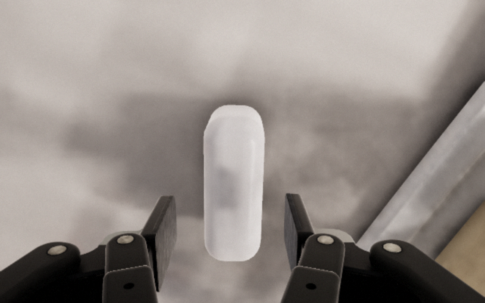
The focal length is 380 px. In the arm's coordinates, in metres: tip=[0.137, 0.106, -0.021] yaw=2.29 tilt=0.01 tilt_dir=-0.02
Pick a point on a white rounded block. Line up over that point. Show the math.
White rounded block: at (241, 196)
Spot straight below the gripper: (231, 196)
Error right in the picture: about 0.004 m
Error up in the picture: about 0.000 m
Picture right, in the arm's axes = (cos(yaw), sin(yaw)) = (cos(2.29), sin(2.29)) = (-0.659, 0.752)
Picture up, in the arm's axes = (-sin(yaw), cos(yaw)) = (-0.752, -0.659)
Move = error right * picture right + error up * picture up = 0.004 * (-0.659, 0.752) + 0.000 * (-0.752, -0.659) = (-0.003, 0.003) m
New position = tip + move = (0.137, 0.106) + (-0.003, 0.003) = (0.134, 0.109) m
Length of the move = sqrt((-0.003)^2 + 0.003^2) = 0.004 m
Lined up before moving (within 0.02 m)? 0.004 < 0.02, so yes
